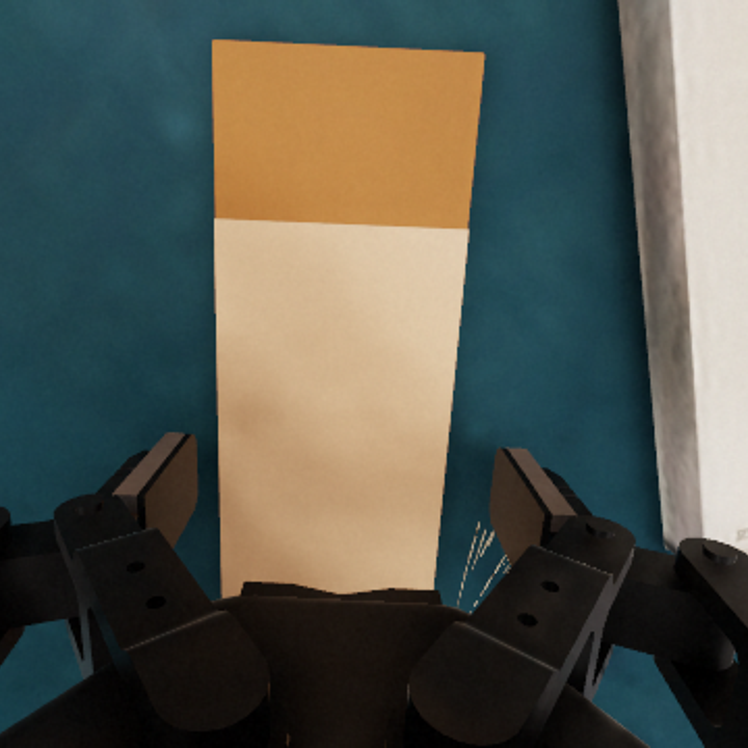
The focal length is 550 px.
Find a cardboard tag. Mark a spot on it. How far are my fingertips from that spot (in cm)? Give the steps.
Where the fingertips would meet: pixel (344, 467), depth ≈ 15.3 cm
Cardboard tag: pixel (327, 156), depth ≈ 14.3 cm
Ahead = object depth - fingertip depth = 14.3 - 15.3 = -1.0 cm
Right of the fingertips ≈ -0.5 cm
Down from the fingertips ≈ -8.2 cm
Straight-line distance = √(ahead² + right² + down²) = √((-1.0)² + (-0.5)² + (-8.2)²) = 8.3 cm
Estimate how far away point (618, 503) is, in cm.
17.3
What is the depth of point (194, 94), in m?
0.141
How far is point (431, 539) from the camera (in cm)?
17.3
